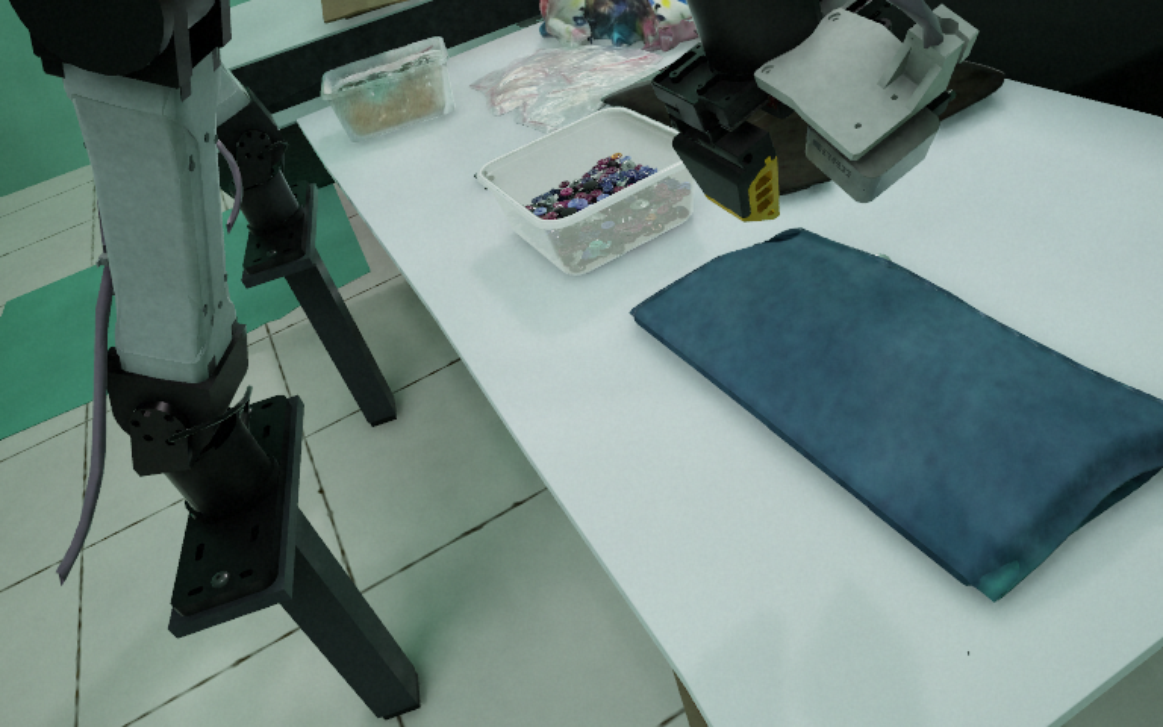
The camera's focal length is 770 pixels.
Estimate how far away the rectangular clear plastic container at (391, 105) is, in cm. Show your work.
Actual size ≈ 17.1 cm
Opposite edges: (333, 109), (448, 72)
Apparent size = √((448 - 333)² + (109 - 72)²) = 121 px
Distance = focal length · actual size / apparent size = 770 · 17.1 / 121 = 108.8 cm
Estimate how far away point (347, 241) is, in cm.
162.0
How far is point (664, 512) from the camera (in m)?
0.503
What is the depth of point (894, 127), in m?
0.323
